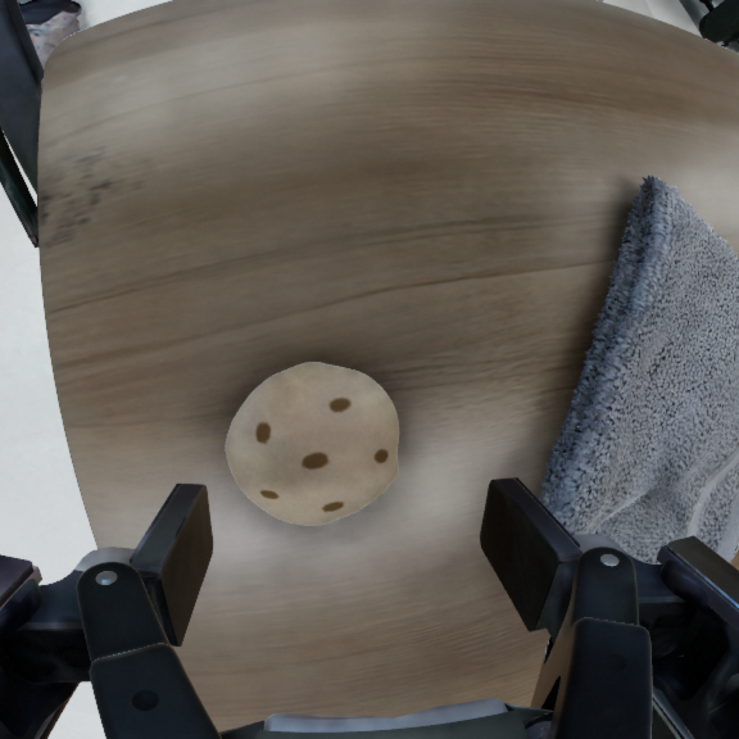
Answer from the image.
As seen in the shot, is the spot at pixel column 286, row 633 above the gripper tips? No
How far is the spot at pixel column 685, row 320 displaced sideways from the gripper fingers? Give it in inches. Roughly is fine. Right: 6 in
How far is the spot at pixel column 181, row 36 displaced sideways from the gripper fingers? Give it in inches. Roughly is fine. Left: 3 in
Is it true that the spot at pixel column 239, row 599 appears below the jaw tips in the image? Yes
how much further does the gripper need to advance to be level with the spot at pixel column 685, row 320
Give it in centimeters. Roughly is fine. 3 cm
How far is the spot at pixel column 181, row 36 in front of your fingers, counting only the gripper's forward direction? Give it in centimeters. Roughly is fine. 7 cm
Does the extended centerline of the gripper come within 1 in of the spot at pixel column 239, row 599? No
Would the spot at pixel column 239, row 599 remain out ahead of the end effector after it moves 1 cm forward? Yes
